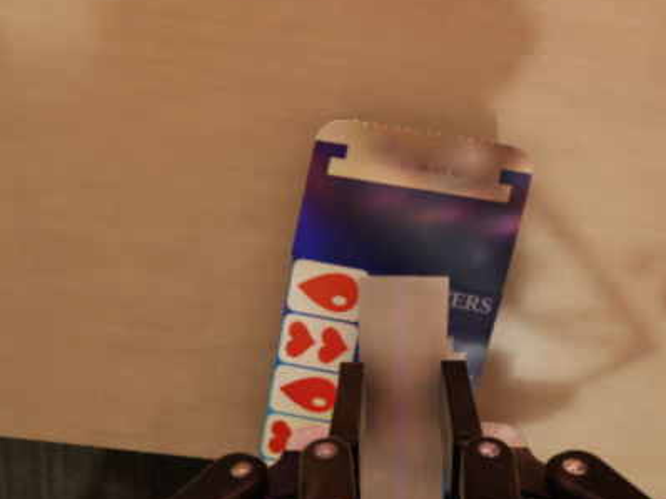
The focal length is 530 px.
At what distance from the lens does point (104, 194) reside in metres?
0.23

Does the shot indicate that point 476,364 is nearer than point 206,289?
Yes

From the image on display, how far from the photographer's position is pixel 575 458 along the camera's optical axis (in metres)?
0.11

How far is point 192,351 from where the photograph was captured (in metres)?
0.24

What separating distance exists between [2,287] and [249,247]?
0.11 m

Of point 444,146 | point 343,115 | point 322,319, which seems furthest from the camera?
point 343,115

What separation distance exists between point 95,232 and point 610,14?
0.22m

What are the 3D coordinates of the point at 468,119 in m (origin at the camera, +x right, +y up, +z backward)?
(0.053, 0.050, -0.206)

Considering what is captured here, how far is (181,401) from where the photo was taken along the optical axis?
24.1 centimetres

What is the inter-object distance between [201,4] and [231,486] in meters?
0.17

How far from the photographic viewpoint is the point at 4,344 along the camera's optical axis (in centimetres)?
24.5

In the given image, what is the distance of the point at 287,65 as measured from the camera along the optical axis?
211 millimetres

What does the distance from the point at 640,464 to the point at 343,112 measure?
204 mm

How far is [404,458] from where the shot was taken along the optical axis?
16.8 cm

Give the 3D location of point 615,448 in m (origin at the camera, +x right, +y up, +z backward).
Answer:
(0.129, -0.091, -0.222)

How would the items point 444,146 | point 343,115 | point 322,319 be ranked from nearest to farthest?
point 444,146 → point 322,319 → point 343,115

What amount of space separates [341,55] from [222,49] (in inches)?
1.76

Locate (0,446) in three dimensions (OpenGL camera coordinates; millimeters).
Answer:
(-674, -408, -1129)

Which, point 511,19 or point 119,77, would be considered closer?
point 511,19

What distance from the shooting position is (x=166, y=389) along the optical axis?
24.0 centimetres

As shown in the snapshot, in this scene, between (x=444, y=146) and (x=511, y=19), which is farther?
(x=511, y=19)

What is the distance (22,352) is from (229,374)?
0.09 m

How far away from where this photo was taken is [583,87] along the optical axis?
0.655ft
